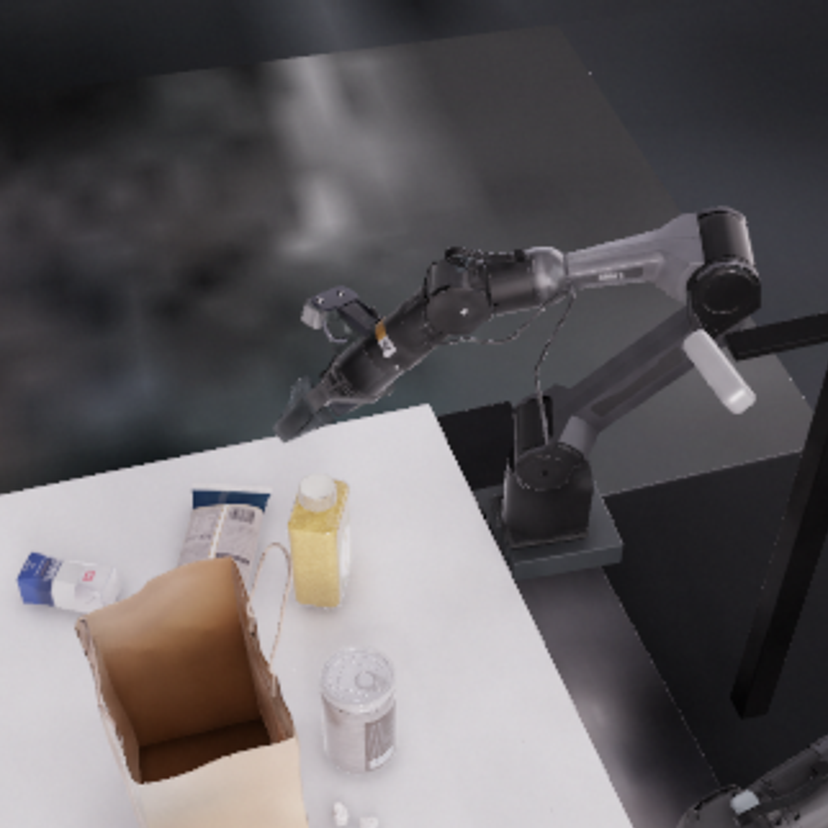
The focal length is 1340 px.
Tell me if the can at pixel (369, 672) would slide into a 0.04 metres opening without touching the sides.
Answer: no
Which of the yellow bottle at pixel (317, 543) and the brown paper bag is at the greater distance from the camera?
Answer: the yellow bottle
